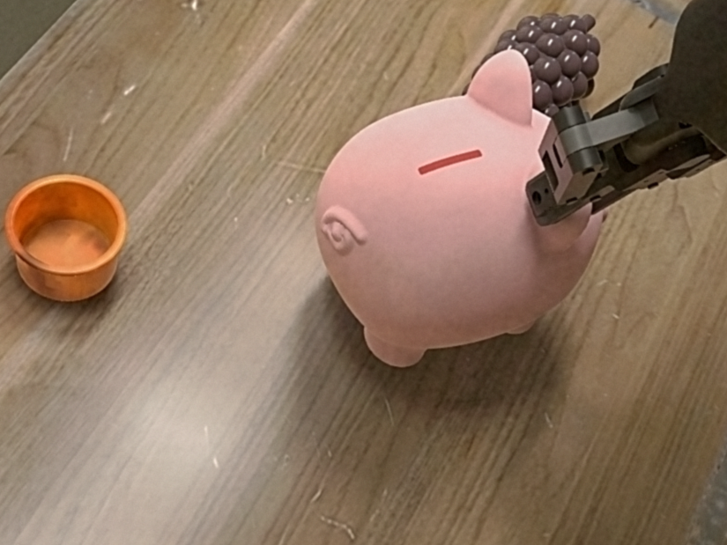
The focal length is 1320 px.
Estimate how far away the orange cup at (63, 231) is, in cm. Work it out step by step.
Actual size ≈ 6.4 cm
Edges: (43, 295), (81, 177)
Apparent size = √((81 - 43)² + (295 - 177)²) = 124 px
Depth = focal length × actual size / apparent size = 1320 × 6.4 / 124 = 68.1 cm
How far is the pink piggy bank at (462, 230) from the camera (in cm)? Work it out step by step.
Actual size ≈ 12.5 cm
Edges: (396, 112), (519, 333)
Apparent size = √((519 - 396)² + (333 - 112)²) = 253 px
Depth = focal length × actual size / apparent size = 1320 × 12.5 / 253 = 65.2 cm
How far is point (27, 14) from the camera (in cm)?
185.2
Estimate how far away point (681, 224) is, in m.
0.803
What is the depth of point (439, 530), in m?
0.678
